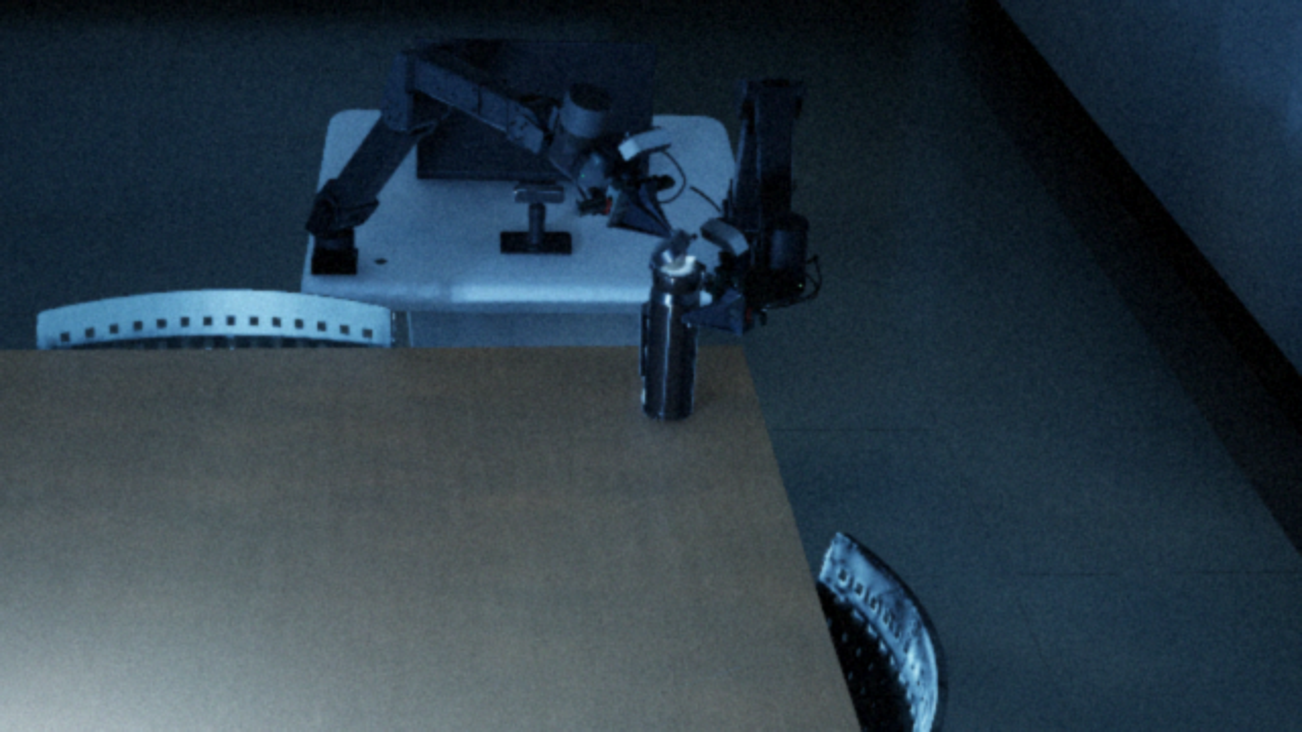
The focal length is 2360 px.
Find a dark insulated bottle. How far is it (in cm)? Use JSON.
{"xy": [668, 330], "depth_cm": 301.2}
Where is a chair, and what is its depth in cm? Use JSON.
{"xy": [257, 303], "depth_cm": 329.0}
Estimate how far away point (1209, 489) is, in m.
4.608
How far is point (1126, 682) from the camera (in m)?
3.946
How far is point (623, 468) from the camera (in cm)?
294.5
